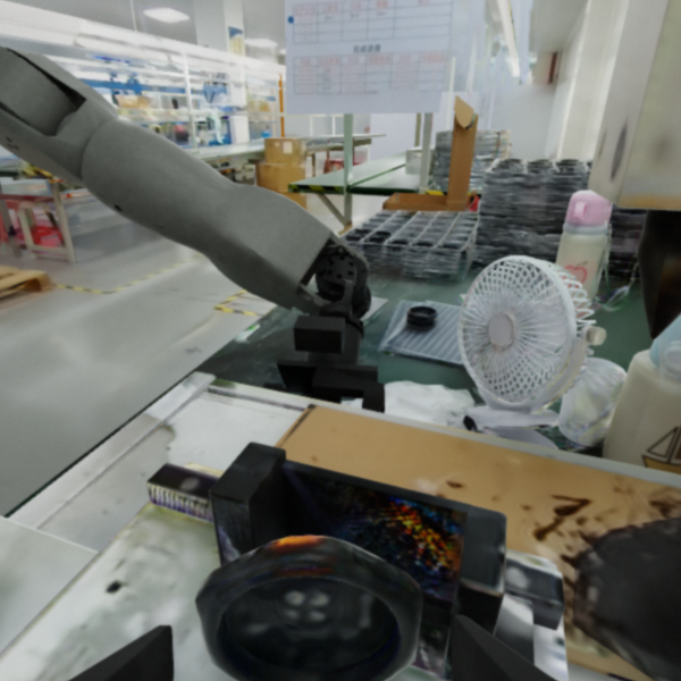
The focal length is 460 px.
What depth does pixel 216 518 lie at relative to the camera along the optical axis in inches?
5.09

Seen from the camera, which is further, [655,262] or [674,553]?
[674,553]

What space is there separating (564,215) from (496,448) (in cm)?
90.0

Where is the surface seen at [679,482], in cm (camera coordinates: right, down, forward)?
(18.7, 7.9, 25.3)

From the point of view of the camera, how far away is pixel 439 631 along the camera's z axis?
0.381 feet

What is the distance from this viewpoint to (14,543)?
0.182m

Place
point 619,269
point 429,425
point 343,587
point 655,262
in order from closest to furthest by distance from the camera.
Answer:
point 343,587, point 655,262, point 429,425, point 619,269

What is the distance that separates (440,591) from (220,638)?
2.69 inches

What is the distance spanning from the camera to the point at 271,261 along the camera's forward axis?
1.618ft

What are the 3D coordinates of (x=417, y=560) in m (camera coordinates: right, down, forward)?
(0.023, 0.067, 0.138)

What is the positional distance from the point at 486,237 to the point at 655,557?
958 millimetres

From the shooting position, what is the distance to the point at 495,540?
117 mm

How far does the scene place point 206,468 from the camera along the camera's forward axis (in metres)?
0.198

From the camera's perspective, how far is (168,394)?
0.325 meters

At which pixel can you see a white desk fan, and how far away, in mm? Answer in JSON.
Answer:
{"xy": [506, 339], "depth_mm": 462}

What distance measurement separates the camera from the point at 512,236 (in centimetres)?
105.6

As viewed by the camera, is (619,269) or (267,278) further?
(619,269)

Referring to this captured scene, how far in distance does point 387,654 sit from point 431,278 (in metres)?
0.955

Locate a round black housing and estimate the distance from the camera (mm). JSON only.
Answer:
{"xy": [342, 610], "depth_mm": 114}
